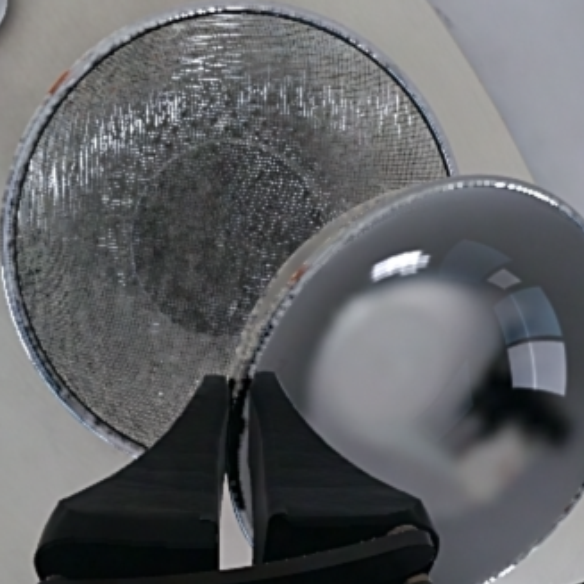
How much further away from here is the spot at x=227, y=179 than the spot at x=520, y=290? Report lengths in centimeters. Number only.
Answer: 9.4
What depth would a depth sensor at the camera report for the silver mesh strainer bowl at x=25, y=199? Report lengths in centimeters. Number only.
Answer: 16.7
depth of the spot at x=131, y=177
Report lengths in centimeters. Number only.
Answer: 23.5
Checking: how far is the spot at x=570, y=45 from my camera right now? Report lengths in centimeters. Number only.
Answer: 22.7
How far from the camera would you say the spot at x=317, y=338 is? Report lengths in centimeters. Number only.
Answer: 15.7
